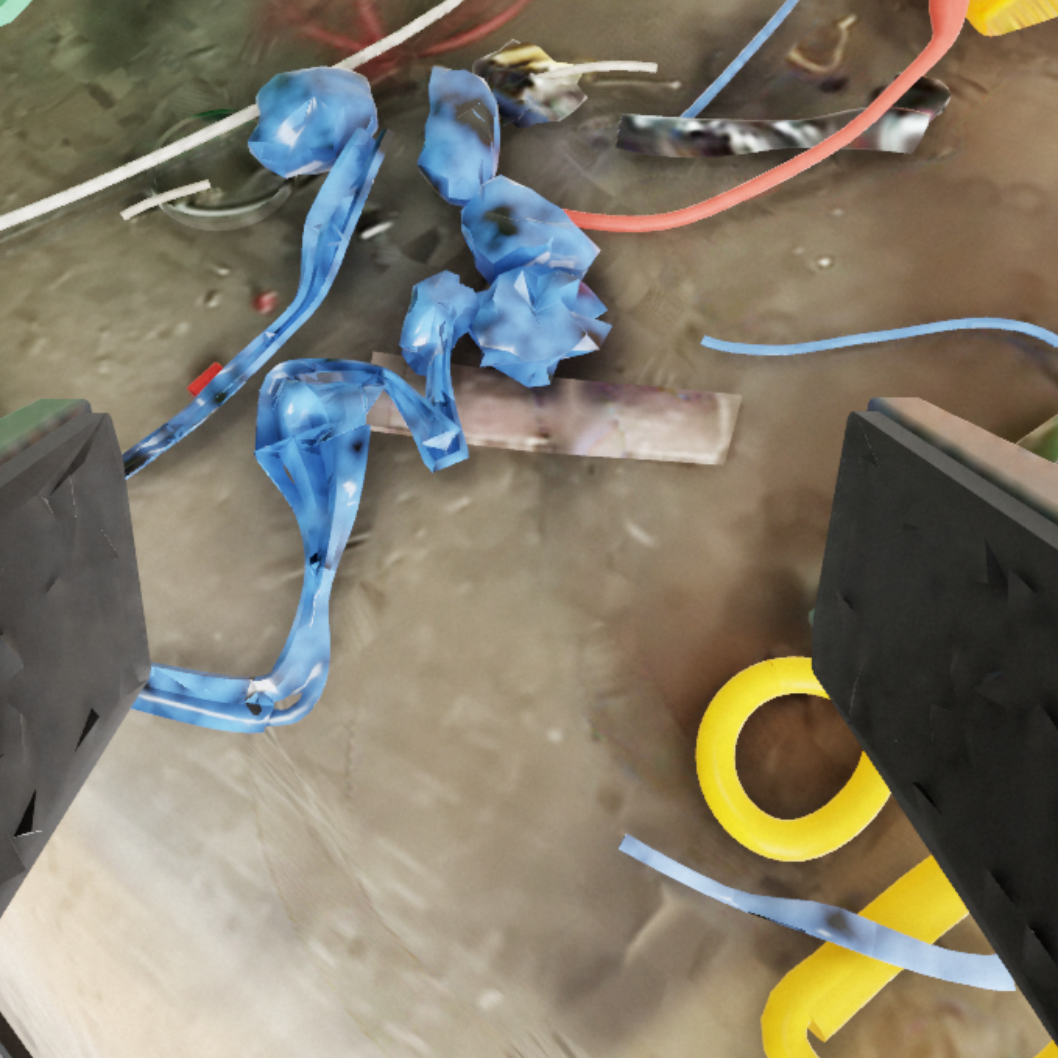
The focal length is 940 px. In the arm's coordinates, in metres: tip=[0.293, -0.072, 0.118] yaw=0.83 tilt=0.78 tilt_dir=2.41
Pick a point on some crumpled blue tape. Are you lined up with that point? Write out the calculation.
Crumpled blue tape: at (532, 313)
Where the gripper would land, going straight down: (484, 756)
Offset right in the image ≈ 0.011 m
Offset up in the image ≈ 0.092 m
Image right, in the arm's axes = (cos(yaw), sin(yaw)) = (cos(0.83), sin(0.83)) = (0.675, 0.738)
Image up, in the arm's axes = (-sin(yaw), cos(yaw)) = (-0.738, 0.675)
Move = offset right * image right + offset up * image up = 0.011 * (0.675, 0.738) + 0.092 * (-0.738, 0.675) = (-0.060, 0.070) m
Target = tip + move = (0.293, -0.072) + (-0.060, 0.070) = (0.233, -0.002) m
Length of the move = sqrt((-0.060)^2 + 0.070^2) = 0.092 m
Lined up (within 0.02 m)? 0.092 >= 0.02, so no
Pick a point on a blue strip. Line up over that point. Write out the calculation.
Blue strip: at (839, 921)
Where the gripper would land, going straight down: (484, 756)
Offset right in the image ≈ 0.060 m
Offset up in the image ≈ -0.030 m
Image right, in the arm's axes = (cos(yaw), sin(yaw)) = (cos(0.83), sin(0.83)) = (0.675, 0.738)
Image up, in the arm's axes = (-sin(yaw), cos(yaw)) = (-0.738, 0.675)
Move = offset right * image right + offset up * image up = 0.060 * (0.675, 0.738) + (-0.030) * (-0.738, 0.675) = (0.063, 0.024) m
Target = tip + move = (0.293, -0.072) + (0.063, 0.024) = (0.356, -0.048) m
Length of the move = sqrt(0.063^2 + 0.024^2) = 0.067 m
Already lined up (within 0.02 m)? 0.067 >= 0.02, so no
